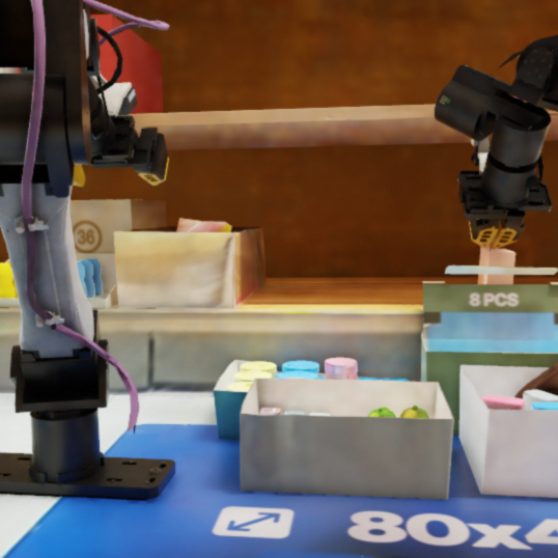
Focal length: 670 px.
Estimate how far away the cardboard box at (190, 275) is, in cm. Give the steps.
True span ≈ 10.4 cm
Edge pixels: (190, 232), (190, 308)
Apparent span = 308 - 232 = 76 px
Distance = focal length × true span / apparent span = 670 × 10.4 / 76 = 91.7 cm
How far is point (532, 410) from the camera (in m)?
0.587
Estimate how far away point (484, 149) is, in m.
0.874
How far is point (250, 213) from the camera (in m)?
1.301
